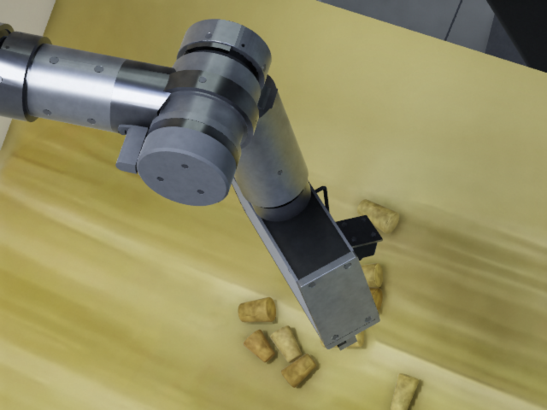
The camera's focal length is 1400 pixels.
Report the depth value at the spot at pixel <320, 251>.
93.0 cm
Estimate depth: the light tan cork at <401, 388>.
125.0 cm
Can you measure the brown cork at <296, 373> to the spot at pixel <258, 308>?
7.1 cm
